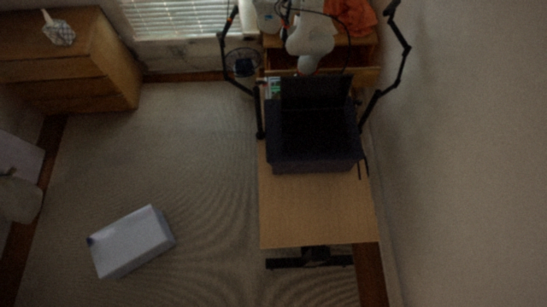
estimated depth of point column 189, row 267 ... 204 cm.
front-most of the box at pixel column 129, row 234, point column 267, row 148 ... Point column 267, row 148.
the chest lowest drawer at pixel column 97, row 101/the storage tub at pixel column 319, row 165 farther from lens ... The chest lowest drawer.
sensor-to-point column 107, row 94 distance ... 235 cm.
camera depth of point column 89, row 242 ... 189 cm.
more distant of point column 391, row 255 / point column 342, row 104 ... Point column 391, row 255.
lens-to-point column 213, row 37 distance ... 243 cm.
the box at pixel column 129, row 234 to the storage tub at pixel column 319, row 165 straight line ... 140 cm.
